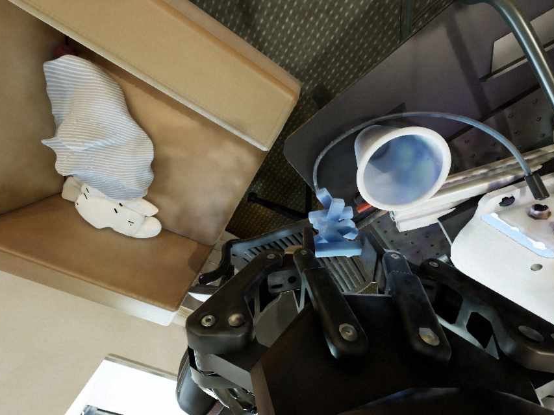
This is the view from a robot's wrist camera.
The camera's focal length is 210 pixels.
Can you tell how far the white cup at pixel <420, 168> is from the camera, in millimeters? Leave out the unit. 226
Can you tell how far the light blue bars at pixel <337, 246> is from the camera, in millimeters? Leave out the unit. 158
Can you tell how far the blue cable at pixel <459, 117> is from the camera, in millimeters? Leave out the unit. 208
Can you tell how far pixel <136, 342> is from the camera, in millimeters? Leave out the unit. 754
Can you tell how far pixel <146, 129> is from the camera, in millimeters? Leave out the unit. 613
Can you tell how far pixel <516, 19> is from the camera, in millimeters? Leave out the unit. 172
